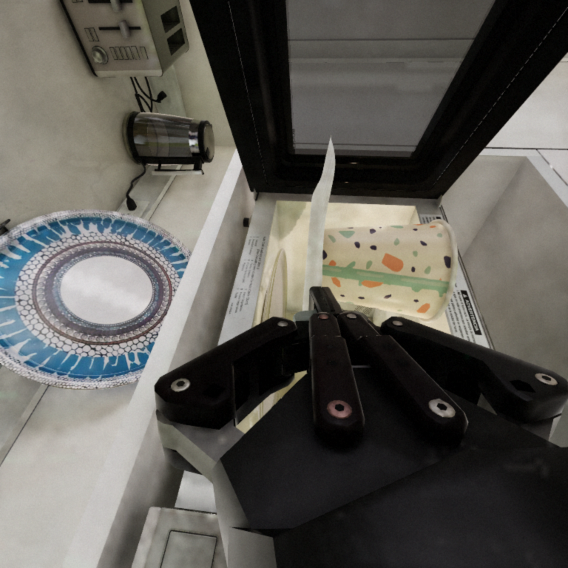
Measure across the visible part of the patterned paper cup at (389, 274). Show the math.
Real size: about 7.3 cm
Edges: (389, 225), (389, 311)
Size in pixels = 311 - 225 = 86 px
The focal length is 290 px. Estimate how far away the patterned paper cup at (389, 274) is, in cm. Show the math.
Depth = focal length * real size / size in pixels = 290 * 7.3 / 86 = 24.6 cm
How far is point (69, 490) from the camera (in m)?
0.49
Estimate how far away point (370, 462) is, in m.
0.06
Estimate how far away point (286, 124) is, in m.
0.32
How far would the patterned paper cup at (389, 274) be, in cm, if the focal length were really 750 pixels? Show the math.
Depth = focal length * real size / size in pixels = 750 * 7.3 / 86 = 63.7 cm
